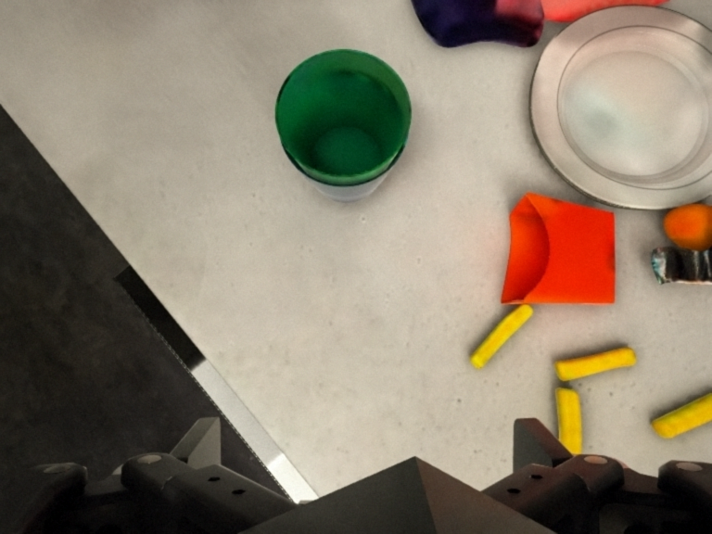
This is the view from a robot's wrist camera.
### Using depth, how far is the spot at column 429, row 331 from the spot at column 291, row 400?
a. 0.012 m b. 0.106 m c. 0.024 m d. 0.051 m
b. 0.106 m

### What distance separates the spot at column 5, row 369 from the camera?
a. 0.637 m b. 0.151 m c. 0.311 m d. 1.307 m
d. 1.307 m

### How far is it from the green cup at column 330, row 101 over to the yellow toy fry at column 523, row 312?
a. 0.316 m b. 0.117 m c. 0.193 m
c. 0.193 m

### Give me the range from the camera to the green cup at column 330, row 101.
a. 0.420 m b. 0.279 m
a. 0.420 m

